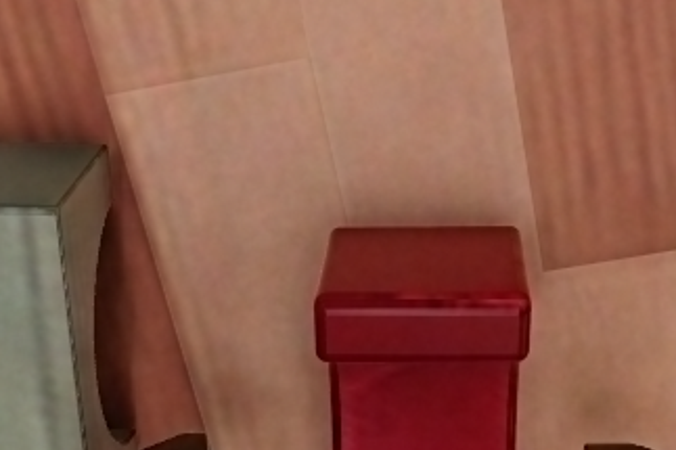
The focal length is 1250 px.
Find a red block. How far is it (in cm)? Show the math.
Location: (396, 409)
Opposite edges: (330, 436), (516, 436)
Size in the image = 516 - 330 = 186 px
True size ≈ 2.9 cm
Distance = focal length * true size / size in the image = 1250 * 2.9 / 186 = 19.5 cm
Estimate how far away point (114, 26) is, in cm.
18.0
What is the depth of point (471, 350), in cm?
16.9
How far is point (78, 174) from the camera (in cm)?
17.4
